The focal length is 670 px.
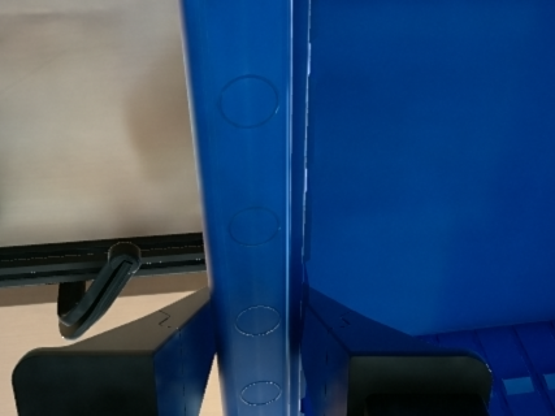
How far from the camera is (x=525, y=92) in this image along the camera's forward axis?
0.377 metres

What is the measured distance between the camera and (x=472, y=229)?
443 mm

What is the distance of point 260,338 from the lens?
6.47 inches

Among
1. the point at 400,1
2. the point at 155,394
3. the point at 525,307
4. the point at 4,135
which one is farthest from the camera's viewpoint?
the point at 525,307

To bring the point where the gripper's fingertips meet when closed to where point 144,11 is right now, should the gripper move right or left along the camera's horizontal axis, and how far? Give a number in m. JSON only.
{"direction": "left", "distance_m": 0.064}

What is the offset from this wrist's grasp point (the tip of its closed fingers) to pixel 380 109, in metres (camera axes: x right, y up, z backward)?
(0.061, 0.081, -0.163)

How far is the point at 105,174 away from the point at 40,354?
29.8 cm

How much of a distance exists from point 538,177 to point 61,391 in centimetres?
35.7

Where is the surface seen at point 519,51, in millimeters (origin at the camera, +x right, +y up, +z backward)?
(128, 83, -358)

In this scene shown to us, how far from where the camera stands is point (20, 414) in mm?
137

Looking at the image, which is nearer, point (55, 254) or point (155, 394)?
point (155, 394)

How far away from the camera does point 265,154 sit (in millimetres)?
128

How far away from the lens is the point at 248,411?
0.185 meters

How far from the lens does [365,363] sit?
0.436 ft

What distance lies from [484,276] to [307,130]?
368 mm

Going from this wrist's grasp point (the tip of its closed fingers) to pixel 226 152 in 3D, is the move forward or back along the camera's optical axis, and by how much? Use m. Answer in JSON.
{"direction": "back", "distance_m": 0.081}

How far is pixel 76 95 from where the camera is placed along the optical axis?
0.375 meters

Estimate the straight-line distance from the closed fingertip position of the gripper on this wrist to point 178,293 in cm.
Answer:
32.5

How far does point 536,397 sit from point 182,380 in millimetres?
386

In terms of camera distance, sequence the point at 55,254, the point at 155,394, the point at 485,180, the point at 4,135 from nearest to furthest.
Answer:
the point at 155,394 → the point at 4,135 → the point at 485,180 → the point at 55,254

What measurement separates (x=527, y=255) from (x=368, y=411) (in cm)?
37.0

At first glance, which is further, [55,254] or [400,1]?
[55,254]

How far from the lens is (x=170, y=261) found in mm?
464

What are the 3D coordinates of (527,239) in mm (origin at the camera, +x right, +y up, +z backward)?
(169, -22, -458)

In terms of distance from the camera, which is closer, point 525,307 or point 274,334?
point 274,334

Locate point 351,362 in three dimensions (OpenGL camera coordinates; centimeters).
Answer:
(1.5, -3.0, -13.3)

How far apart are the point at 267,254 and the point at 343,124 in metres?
0.238
